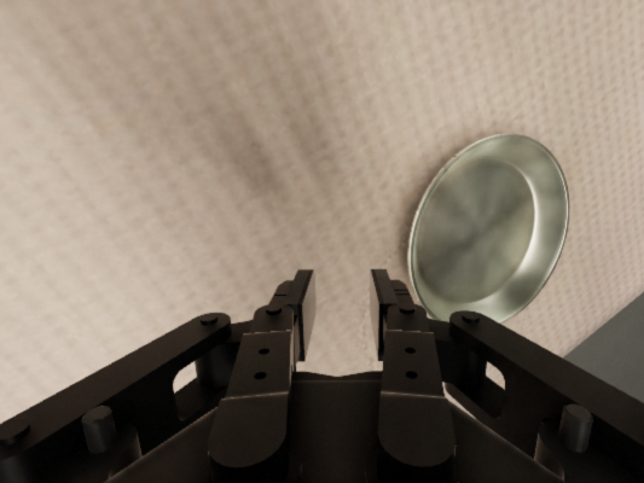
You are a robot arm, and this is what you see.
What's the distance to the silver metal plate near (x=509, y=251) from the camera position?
Around 27.0 cm.
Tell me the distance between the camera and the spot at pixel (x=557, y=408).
Around 7.4 cm.
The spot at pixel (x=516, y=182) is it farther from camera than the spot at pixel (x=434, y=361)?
Yep.
